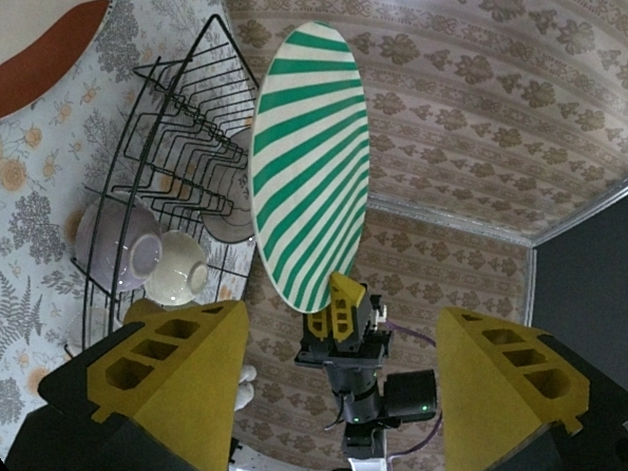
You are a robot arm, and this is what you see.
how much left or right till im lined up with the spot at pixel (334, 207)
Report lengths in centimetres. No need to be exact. 1 centimetre to the left
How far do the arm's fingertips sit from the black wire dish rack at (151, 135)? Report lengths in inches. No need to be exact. Around 8 inches
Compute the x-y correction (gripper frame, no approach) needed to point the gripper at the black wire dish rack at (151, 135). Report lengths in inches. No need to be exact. Left 6 inches and up 2 inches
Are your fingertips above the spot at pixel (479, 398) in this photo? Yes
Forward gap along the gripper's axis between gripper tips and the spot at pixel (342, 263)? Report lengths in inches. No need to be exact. Around 7 inches
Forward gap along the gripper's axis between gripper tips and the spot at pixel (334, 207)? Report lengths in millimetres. Around 172 millimetres
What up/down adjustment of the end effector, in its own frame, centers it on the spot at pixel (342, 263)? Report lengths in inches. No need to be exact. Down 4 inches
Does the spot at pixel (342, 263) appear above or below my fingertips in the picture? Above
